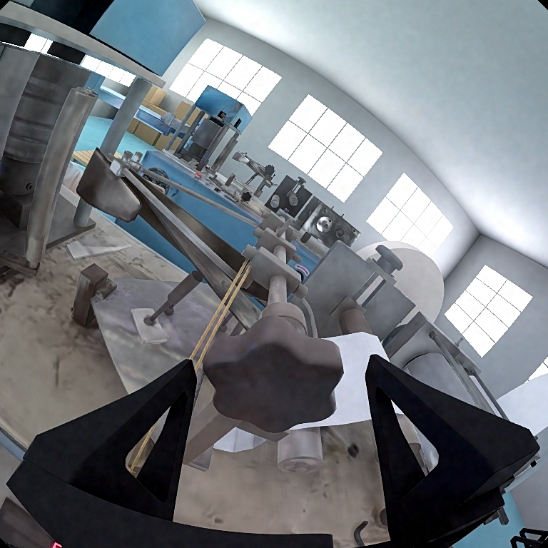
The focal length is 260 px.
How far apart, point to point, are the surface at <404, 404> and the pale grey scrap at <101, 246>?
About 56.2 cm
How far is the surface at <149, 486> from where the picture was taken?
About 6.8 cm
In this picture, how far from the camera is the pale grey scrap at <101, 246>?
About 45.7 cm
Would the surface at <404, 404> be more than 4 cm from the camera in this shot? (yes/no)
Yes
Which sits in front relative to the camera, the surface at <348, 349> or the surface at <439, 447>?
The surface at <439, 447>
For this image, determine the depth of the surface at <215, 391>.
About 10.4 cm
